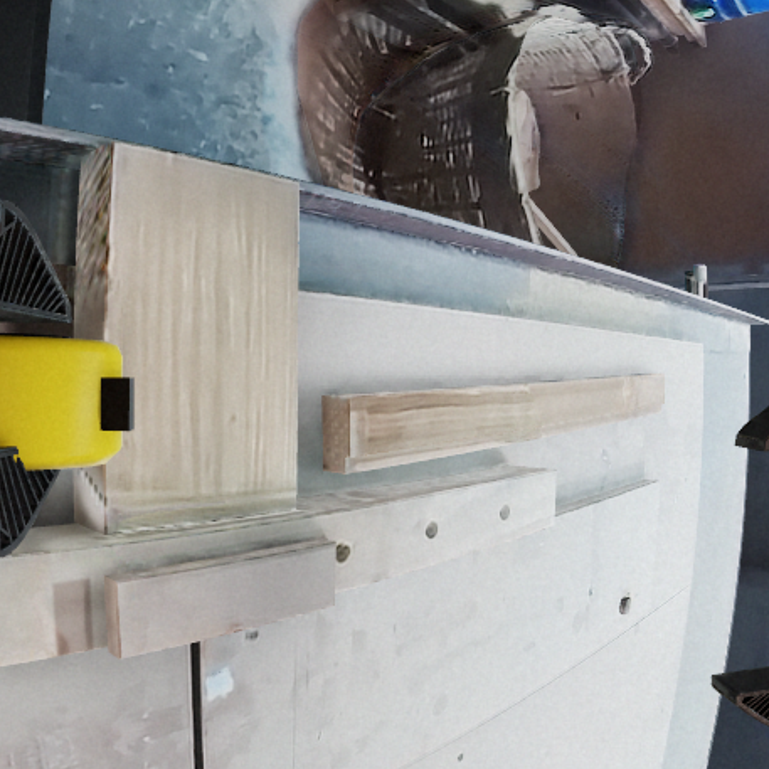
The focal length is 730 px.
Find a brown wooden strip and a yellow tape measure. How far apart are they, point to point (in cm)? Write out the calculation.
Brown wooden strip: pixel (431, 434), depth ~ 37.8 cm
Yellow tape measure: pixel (14, 403), depth ~ 16.2 cm
Offset across the image ~ 14.1 cm
Depth offset = 37.8 - 16.2 = 21.6 cm
Distance = sqrt(offset across the image**2 + depth offset**2) = sqrt(14.1**2 + 21.6**2) = 25.8 cm
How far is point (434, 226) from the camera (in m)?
0.400
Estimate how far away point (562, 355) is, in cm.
51.4
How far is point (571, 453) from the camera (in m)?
0.523
